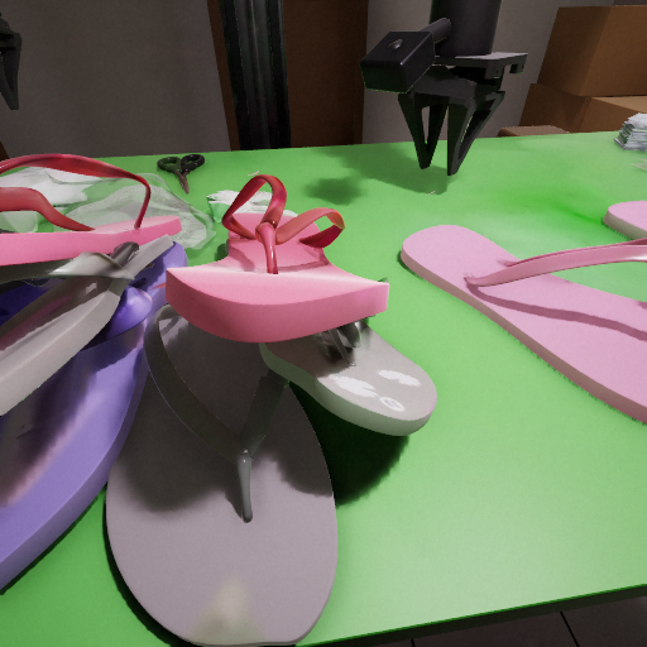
The camera sees the pink flip flop at column 282, row 283 at a depth of 4.6 inches.
Out of the scissors at column 181, row 164 and the grey flip flop at column 73, row 310, closest to the camera is the grey flip flop.
Between pixel column 544, row 451 and pixel column 191, row 276, the more distant from the lens is pixel column 544, row 451.
Depth comparison of pixel column 344, row 554 and pixel column 501, row 308: the farther is pixel column 501, row 308.
The range from the camera to pixel column 432, row 578 is 5.3 inches.
